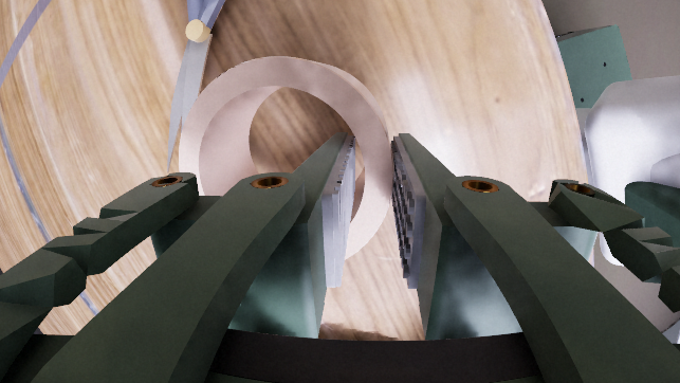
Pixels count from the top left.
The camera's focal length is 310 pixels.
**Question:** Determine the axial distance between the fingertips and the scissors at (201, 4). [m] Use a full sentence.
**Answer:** Only counting the approach direction, the scissors are forward of the fingertip plane by 0.045 m.

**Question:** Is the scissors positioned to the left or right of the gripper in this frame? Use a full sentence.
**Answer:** The scissors are positioned to the gripper's left.

